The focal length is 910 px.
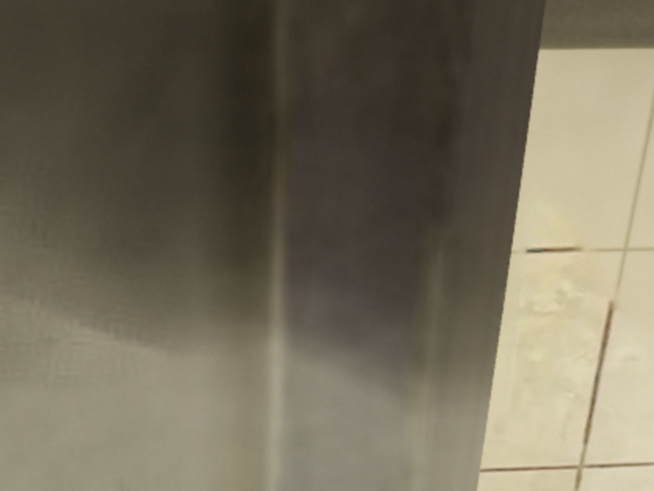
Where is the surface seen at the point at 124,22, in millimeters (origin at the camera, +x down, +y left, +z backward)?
(-31, 29, -128)

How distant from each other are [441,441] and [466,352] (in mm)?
16

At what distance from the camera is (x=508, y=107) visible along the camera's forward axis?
120 millimetres

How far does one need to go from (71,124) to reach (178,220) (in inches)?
0.86

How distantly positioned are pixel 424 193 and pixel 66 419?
74mm

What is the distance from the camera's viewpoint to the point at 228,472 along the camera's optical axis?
0.162 meters

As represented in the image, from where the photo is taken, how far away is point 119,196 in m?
0.139

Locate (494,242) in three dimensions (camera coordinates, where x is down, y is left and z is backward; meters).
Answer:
(0.000, -0.023, -0.128)

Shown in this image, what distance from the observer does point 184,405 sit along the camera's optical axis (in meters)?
0.155

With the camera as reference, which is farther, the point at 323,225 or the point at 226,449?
the point at 226,449

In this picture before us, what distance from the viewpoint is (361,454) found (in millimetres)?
148

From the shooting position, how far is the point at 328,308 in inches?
5.63

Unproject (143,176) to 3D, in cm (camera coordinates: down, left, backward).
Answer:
(-1.1, 2.8, -13.8)

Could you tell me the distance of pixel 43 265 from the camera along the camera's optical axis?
14.1 cm

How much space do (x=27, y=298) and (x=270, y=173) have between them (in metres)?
0.044

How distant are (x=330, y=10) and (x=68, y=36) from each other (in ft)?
0.122

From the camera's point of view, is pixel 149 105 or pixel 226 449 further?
pixel 226 449

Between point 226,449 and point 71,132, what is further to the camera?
point 226,449

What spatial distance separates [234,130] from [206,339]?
36 mm

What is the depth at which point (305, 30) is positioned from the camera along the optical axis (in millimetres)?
130

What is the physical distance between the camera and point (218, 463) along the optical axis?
161mm
